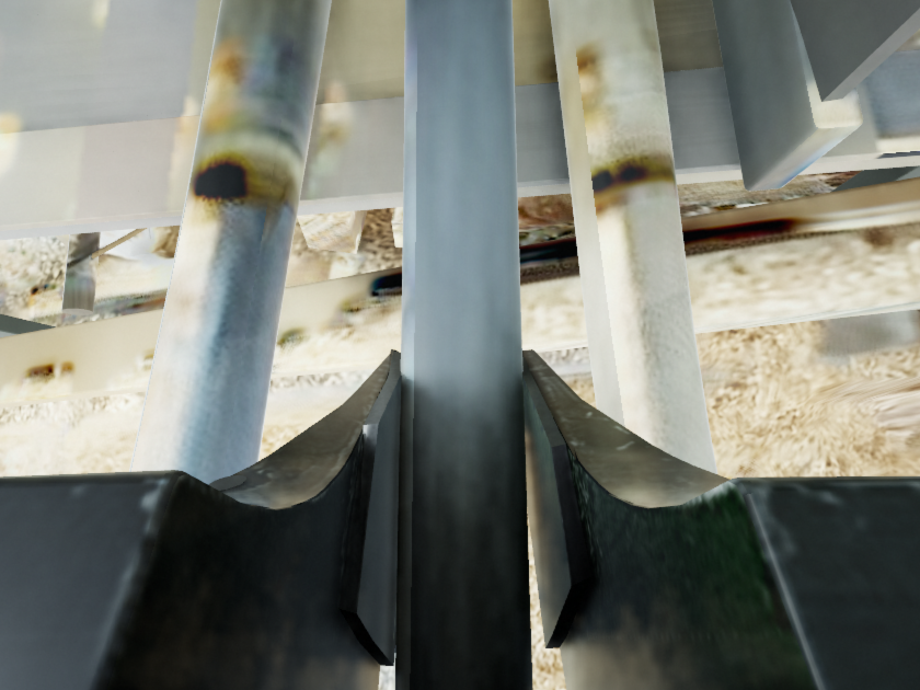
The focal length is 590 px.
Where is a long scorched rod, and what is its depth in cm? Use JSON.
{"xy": [652, 319], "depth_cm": 18.2}
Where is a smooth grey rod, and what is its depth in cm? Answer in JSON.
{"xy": [455, 633], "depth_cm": 10.8}
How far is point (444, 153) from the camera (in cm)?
13.0
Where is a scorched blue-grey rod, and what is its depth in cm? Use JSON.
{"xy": [233, 295], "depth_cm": 17.1}
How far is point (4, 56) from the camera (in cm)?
25.2
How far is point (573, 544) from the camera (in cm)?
8.2
